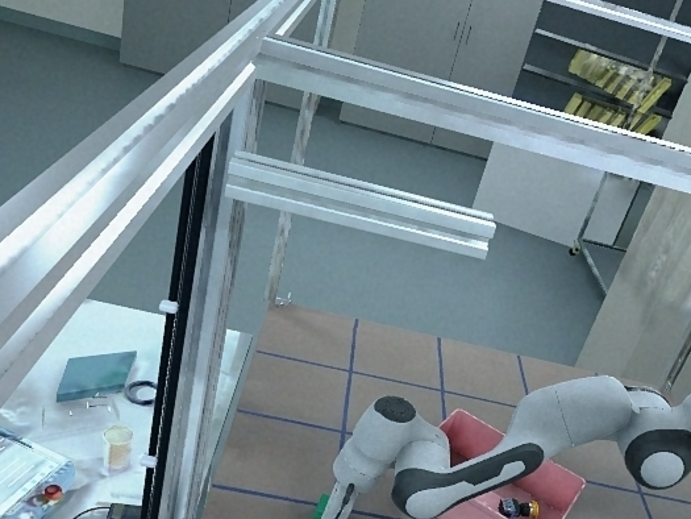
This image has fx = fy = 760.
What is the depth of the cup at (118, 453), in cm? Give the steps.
Actual size ≈ 9.3 cm
Edge pixels: (118, 425), (118, 472)
Size in the image = 472 − 425 = 47 px
Distance = focal length × actual size ÷ size in the image = 760 × 9.3 ÷ 47 = 150.4 cm
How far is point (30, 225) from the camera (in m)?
0.262
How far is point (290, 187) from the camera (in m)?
0.587
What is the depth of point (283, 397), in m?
1.746
